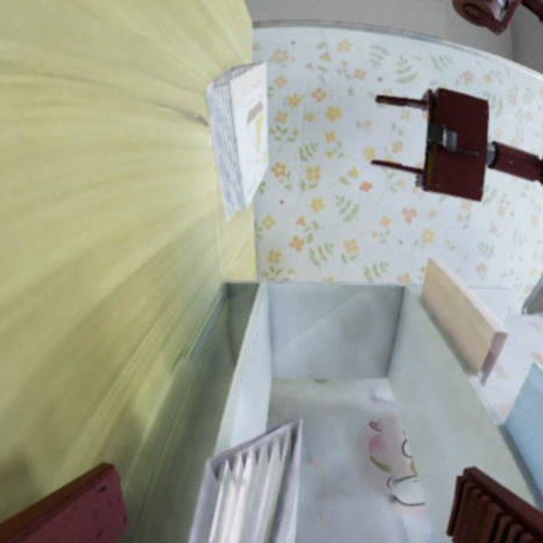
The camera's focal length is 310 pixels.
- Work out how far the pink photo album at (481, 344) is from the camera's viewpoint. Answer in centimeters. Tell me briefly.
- About 18.9 cm.
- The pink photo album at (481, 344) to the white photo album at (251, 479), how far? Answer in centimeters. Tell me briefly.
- approx 18.9 cm
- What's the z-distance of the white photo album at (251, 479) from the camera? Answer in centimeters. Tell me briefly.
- 11.6 cm from the camera.
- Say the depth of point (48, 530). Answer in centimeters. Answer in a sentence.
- It's about 3.4 cm away.
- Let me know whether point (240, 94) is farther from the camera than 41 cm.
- no
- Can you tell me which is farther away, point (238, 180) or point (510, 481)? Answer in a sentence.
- My answer is point (238, 180).
